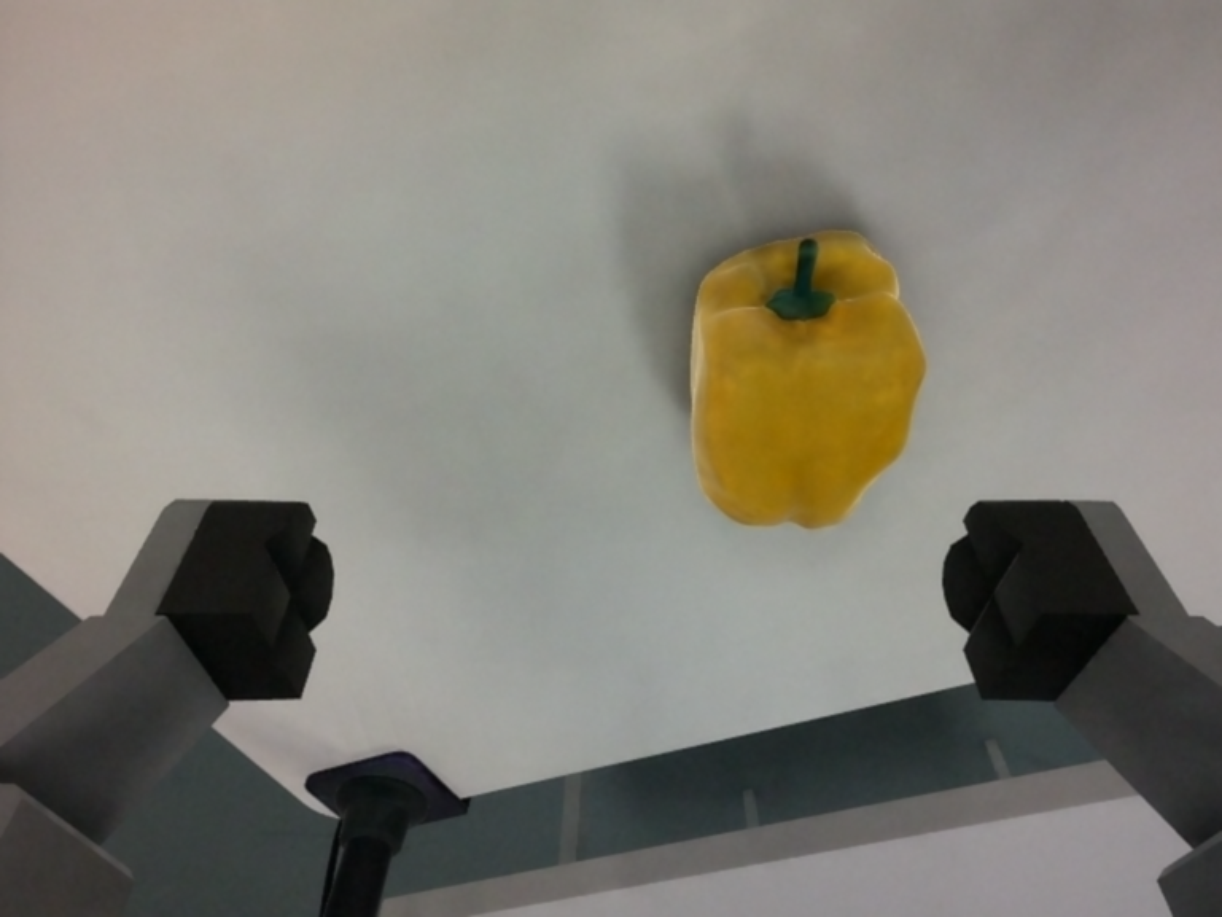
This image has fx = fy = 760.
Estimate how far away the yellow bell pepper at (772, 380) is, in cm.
21.3
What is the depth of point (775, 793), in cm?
179.6
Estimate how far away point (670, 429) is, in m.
0.299
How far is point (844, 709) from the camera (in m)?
0.399
